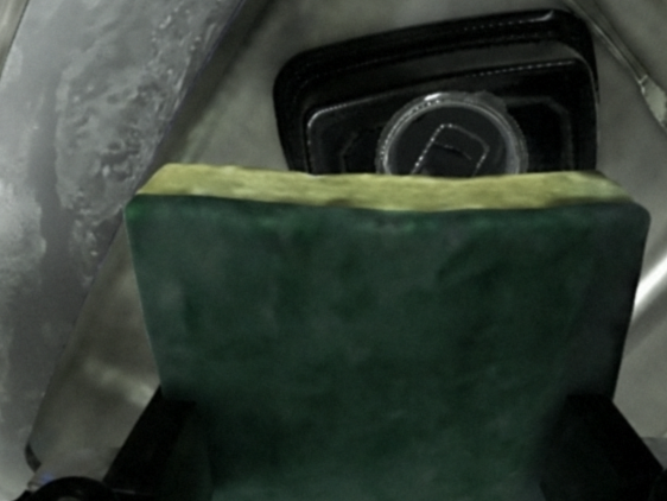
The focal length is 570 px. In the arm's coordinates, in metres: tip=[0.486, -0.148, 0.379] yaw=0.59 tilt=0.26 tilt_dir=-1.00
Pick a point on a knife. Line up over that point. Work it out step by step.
Knife: at (586, 0)
Where the gripper would land: (362, 53)
Offset right in the image ~ 0.149 m
Offset up in the image ~ 0.042 m
Image right, in the arm's axes = (cos(yaw), sin(yaw)) = (cos(0.59), sin(0.59)) = (0.831, 0.556)
Image up, in the arm's axes = (-sin(yaw), cos(yaw)) = (-0.556, 0.831)
Move = offset right * image right + offset up * image up = 0.149 * (0.831, 0.556) + 0.042 * (-0.556, 0.831) = (0.100, 0.118) m
Goal = tip + move = (0.486, -0.148) + (0.100, 0.118) = (0.586, -0.030) m
Distance to move = sqrt(0.100**2 + 0.118**2) = 0.155 m
Lined up to begin with (within 0.02 m)? 0.155 >= 0.02, so no
